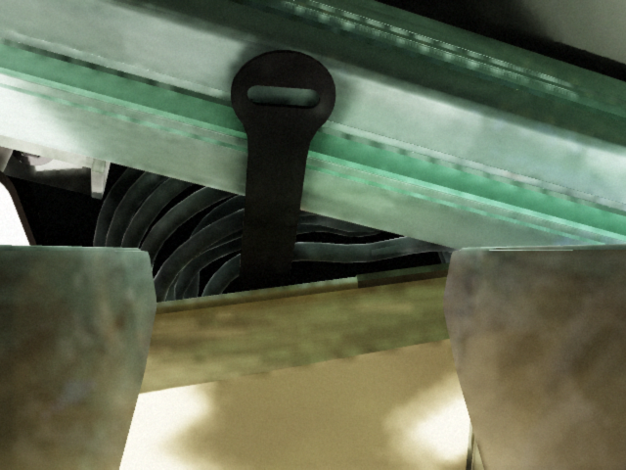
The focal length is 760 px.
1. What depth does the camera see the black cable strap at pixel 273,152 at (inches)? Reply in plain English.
Its depth is about 6.4 in.
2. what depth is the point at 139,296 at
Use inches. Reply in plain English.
Roughly 4.2 in.
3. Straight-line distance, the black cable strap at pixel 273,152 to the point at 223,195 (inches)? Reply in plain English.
Looks like 1.5 in.
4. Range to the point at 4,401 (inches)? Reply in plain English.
Around 2.4 in.
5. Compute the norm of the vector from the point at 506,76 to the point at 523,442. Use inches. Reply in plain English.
About 4.6 in apart.
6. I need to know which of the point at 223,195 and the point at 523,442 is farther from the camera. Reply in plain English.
I'd go with the point at 223,195.
